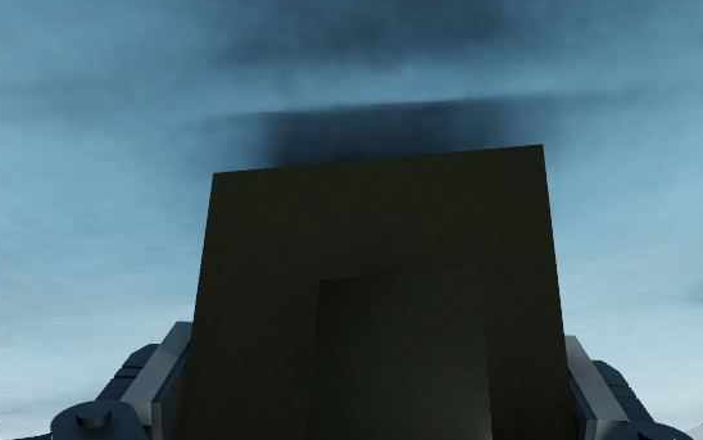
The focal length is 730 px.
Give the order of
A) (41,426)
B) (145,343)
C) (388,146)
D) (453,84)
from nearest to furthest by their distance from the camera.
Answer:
1. (453,84)
2. (388,146)
3. (145,343)
4. (41,426)

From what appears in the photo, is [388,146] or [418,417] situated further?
[388,146]

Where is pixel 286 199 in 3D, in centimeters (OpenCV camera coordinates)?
(-1.2, -0.4, 14.0)

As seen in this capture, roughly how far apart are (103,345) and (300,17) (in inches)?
8.53

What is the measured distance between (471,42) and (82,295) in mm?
168

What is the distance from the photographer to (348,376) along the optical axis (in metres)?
0.127

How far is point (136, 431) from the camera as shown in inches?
4.13

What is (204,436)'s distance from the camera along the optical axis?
4.89 inches

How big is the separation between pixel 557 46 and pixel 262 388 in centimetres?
8.2

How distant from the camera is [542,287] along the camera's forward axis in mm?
130

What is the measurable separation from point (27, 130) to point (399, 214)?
0.079 meters

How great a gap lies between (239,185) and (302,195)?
0.012 metres

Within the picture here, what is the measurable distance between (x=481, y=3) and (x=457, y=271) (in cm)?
4.7

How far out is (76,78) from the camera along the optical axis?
137mm

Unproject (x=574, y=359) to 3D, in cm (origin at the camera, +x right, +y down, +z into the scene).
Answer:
(4.1, 2.6, 13.4)

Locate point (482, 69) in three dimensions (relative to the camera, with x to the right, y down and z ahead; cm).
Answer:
(2.5, -2.9, 14.1)

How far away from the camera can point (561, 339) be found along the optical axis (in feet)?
0.412

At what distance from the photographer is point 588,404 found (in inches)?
4.63

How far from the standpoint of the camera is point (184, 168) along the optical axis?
0.558 feet

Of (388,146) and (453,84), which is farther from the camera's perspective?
(388,146)

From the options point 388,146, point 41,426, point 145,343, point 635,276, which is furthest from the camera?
point 41,426

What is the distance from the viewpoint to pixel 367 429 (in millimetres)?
123

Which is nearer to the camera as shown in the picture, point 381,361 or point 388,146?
point 381,361
